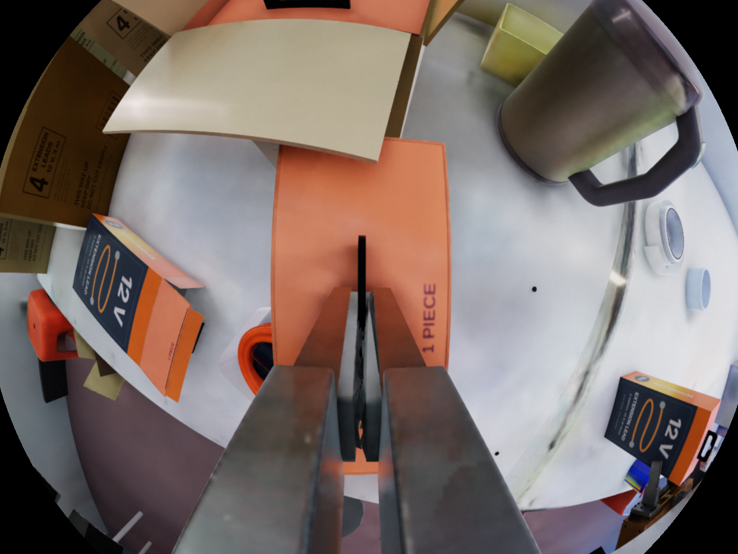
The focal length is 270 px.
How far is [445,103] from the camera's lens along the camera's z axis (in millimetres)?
261

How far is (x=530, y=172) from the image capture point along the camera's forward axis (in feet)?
0.830

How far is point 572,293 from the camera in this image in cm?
26.1

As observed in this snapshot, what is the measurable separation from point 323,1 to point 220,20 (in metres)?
0.056

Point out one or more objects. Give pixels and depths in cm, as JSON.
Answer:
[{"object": "white roll", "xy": [659, 244], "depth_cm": 23.3}, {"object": "brown carton", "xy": [351, 81], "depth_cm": 5.7}, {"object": "jug", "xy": [587, 74], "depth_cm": 11.1}, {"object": "orange box", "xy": [641, 394], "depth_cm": 20.9}]

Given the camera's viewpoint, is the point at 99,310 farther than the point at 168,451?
No

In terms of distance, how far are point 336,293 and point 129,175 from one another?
1.382 feet

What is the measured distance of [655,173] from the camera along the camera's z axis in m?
0.118

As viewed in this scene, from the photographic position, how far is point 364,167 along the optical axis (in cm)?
7.4

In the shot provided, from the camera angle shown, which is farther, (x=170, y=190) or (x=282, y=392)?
(x=170, y=190)

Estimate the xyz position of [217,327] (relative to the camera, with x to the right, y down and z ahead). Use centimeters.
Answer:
(-16.7, 5.5, 25.8)

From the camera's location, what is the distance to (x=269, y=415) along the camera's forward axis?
0.021 m

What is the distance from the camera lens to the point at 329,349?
41 millimetres

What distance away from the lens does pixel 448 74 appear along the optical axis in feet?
0.857

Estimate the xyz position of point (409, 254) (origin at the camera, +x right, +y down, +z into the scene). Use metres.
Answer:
(0.011, -0.006, 0.075)

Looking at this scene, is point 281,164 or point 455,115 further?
point 455,115

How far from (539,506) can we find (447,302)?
48.7 cm

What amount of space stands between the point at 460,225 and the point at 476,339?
120mm
